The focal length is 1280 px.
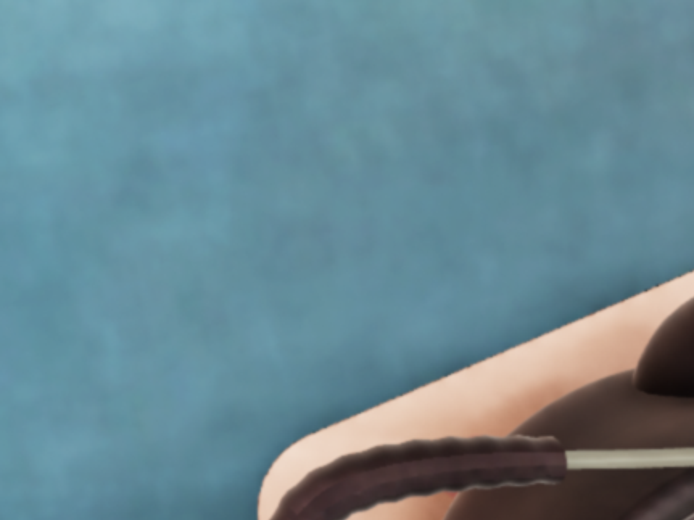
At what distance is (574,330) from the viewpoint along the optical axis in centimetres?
22.8

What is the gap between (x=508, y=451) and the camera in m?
0.152

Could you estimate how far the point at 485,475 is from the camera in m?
0.151

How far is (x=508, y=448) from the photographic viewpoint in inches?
6.03

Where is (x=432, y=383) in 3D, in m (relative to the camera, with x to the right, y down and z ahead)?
(0.015, 0.022, 0.226)

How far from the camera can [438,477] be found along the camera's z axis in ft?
0.490

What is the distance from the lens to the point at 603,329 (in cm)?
22.9

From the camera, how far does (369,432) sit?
22.5 cm

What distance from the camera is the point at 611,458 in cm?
15.7

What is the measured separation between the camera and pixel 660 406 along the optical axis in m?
0.190
